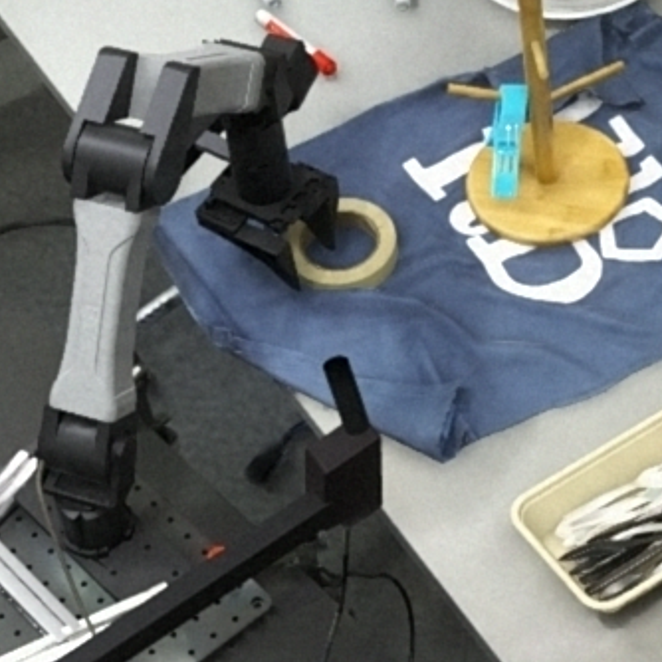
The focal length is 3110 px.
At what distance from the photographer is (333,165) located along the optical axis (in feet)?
10.54

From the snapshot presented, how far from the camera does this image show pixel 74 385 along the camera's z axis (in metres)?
2.75

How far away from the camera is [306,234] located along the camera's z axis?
10.288ft

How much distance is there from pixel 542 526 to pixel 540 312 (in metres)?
0.26

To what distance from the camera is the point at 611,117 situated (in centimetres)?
320.5

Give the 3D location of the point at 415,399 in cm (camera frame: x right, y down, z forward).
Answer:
(8.1, 6.5, 299.3)

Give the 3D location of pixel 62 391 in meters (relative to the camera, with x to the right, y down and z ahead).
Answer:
(-0.238, 0.054, 2.751)

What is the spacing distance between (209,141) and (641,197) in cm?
44.4

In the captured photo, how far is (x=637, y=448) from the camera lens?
2.91 meters

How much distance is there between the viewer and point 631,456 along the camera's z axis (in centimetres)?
290.8

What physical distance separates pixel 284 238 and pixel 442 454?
32.5cm

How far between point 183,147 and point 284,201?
324mm

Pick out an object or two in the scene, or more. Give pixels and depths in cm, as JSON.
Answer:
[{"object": "light blue clamp", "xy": [514, 110], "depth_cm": 305.3}, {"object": "wooden mug tree", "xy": [595, 181], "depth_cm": 314.3}]

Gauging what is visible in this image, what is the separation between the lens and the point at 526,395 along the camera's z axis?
300.0 cm

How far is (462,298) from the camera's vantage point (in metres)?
3.08
